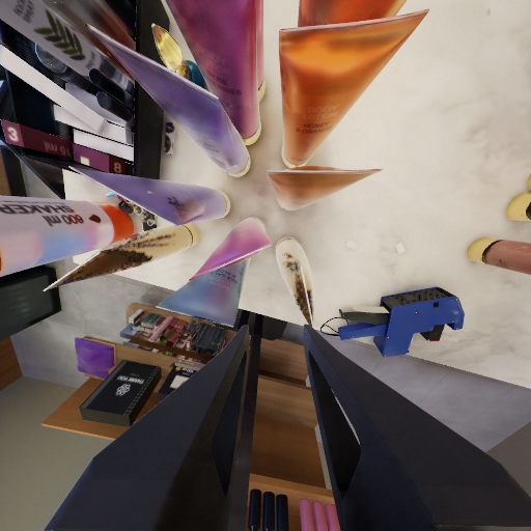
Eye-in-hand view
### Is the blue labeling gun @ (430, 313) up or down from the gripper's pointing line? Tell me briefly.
The gripper should go down.

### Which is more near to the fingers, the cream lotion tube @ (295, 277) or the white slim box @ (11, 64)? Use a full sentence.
Between the white slim box @ (11, 64) and the cream lotion tube @ (295, 277), the end-of-arm tool is nearest to the cream lotion tube.

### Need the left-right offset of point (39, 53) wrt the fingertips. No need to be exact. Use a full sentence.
Measured left/right from the fingertips, point (39, 53) sits 0.30m to the left.

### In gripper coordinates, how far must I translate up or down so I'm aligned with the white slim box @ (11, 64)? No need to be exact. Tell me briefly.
Go 0.23m up.

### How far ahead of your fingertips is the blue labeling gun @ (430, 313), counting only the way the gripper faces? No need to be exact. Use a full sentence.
Along where the gripper points, the separation between its tips and the blue labeling gun is 0.17m.

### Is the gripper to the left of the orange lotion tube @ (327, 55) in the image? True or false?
true

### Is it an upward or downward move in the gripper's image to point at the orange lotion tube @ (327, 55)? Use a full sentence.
In the wrist camera image, pointing straight at the orange lotion tube @ (327, 55) requires the gripper to move up.

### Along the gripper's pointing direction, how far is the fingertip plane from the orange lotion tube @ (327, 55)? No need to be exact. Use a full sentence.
The forward offset of the orange lotion tube @ (327, 55) from the gripper's fingertips along the gripper's pointing direction is 0.05m.

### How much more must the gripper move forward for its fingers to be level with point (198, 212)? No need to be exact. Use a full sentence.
Projected onto the approach axis, the distance from the fingertips to point (198, 212) comes to 0.09m.

